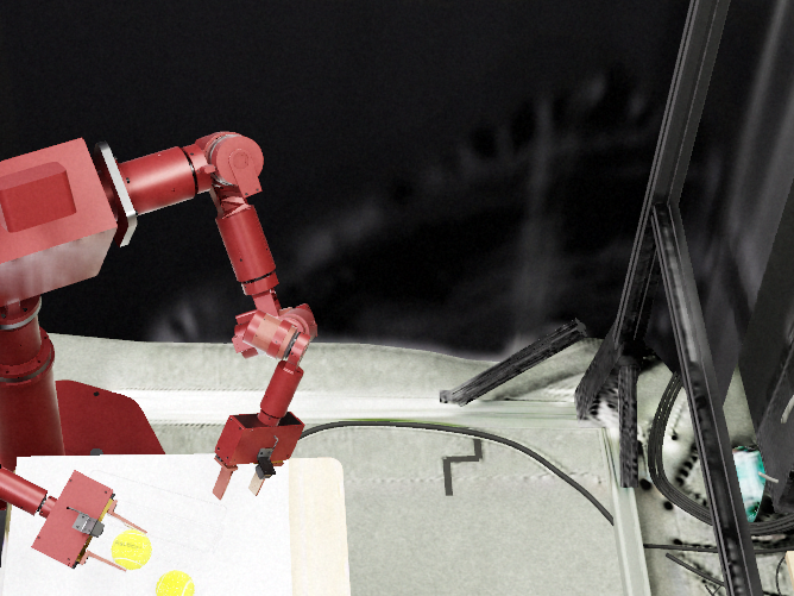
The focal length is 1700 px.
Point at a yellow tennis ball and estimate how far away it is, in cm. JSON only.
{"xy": [138, 547], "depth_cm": 275.5}
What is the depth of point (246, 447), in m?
2.819
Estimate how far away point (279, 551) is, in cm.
297.9
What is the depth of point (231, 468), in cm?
282.6
